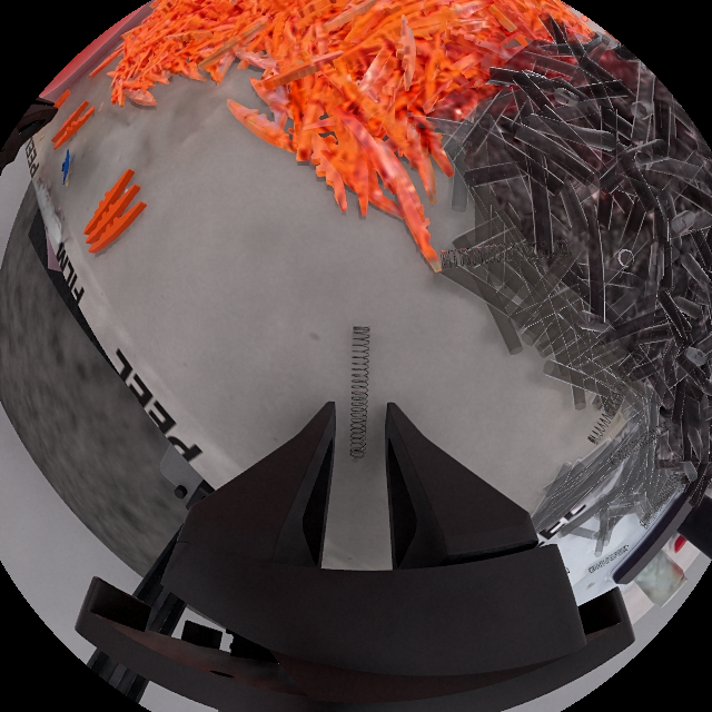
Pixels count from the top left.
Prompt: Does pixel (86, 349) or pixel (183, 597) sit farther from the camera?
Response: Pixel (86, 349)

Prompt: What's the 3D distance pixel (373, 137) to pixel (398, 115)? [millimetres]
Response: 15 millimeters

Prompt: What's the distance from my viewpoint to pixel (128, 421)? [millimetres]
Response: 904 millimeters

Prompt: Could you work out the distance between pixel (128, 421) and pixel (86, 349)? [millimetres]
Response: 388 millimeters

